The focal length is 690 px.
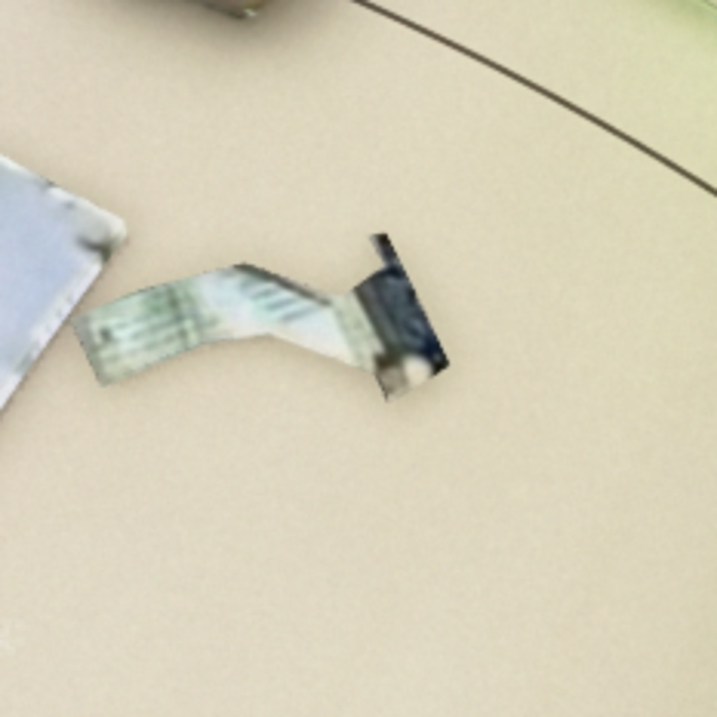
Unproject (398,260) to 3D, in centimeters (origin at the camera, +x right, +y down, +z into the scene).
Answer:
(0.9, -2.2, 15.3)

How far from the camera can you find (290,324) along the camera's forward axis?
0.142 m

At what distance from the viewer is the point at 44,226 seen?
0.138 m

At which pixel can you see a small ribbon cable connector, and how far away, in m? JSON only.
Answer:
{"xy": [404, 336], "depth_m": 0.146}

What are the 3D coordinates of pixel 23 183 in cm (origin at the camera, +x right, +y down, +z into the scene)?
(-7.7, -3.9, 14.1)

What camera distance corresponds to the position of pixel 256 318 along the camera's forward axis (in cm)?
14.1

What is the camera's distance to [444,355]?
0.146 m

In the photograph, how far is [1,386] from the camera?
0.123m

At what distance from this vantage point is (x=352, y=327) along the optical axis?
14.4 centimetres

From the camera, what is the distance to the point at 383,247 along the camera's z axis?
153mm

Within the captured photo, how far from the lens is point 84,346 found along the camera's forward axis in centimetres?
13.2
